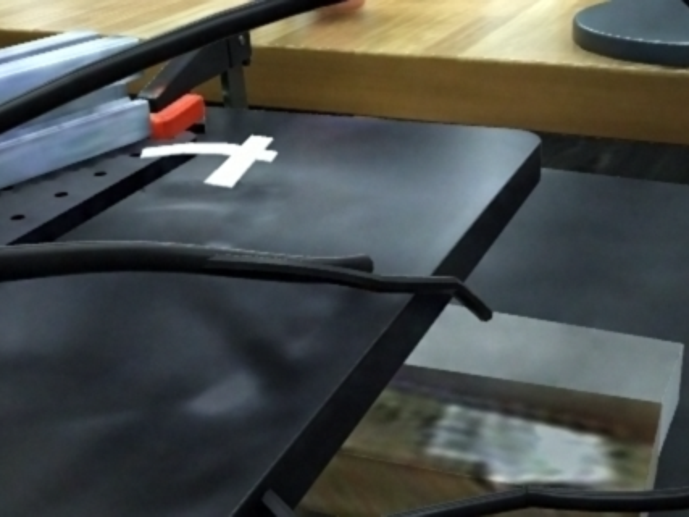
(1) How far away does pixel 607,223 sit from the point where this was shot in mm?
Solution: 1871
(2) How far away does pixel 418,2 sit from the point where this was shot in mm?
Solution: 786
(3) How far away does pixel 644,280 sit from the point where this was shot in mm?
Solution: 1656
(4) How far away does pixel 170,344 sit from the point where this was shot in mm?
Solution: 308
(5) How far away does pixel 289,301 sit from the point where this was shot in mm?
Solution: 331
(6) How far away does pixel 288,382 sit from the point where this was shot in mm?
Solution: 286
